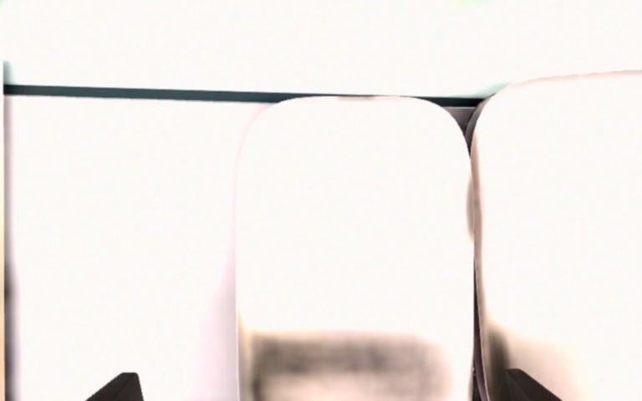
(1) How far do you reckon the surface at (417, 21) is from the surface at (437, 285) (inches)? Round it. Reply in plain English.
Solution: That's roughly 3 inches.
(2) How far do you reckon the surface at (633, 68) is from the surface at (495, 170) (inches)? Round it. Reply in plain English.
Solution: That's roughly 3 inches.
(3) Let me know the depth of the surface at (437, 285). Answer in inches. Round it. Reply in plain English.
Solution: About 5 inches from the camera.
